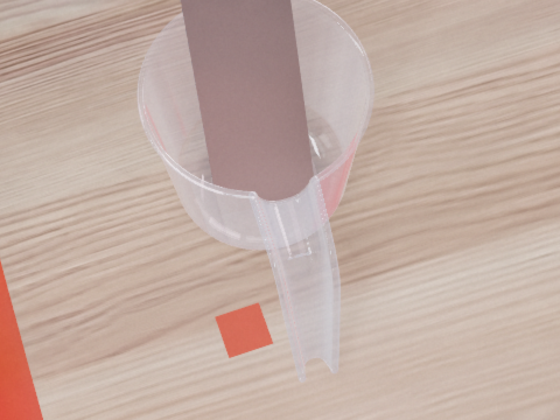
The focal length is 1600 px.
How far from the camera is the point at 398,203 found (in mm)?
704

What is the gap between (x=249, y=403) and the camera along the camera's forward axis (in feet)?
2.192

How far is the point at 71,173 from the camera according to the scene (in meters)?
0.716

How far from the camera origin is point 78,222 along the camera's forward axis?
0.705 metres

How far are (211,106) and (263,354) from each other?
0.350 ft

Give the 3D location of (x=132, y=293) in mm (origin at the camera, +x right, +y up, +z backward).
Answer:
(-64, -36, -690)

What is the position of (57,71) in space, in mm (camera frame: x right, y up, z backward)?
(-103, 64, -738)

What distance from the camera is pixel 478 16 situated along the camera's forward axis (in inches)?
29.21

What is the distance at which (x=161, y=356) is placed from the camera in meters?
0.678

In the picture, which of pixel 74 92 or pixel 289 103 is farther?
pixel 74 92

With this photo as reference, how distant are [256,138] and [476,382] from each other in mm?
138

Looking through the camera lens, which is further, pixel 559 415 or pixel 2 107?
pixel 2 107

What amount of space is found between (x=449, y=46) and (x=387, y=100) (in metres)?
0.040

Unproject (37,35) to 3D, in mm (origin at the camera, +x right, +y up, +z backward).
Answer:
(-113, 82, -746)

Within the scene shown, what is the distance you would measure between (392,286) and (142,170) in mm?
124

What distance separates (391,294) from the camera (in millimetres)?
686

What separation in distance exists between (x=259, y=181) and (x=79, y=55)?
114mm

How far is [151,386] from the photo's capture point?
2.206ft

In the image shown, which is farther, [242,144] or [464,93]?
[464,93]

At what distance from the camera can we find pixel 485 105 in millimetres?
722

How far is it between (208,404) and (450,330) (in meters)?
0.107
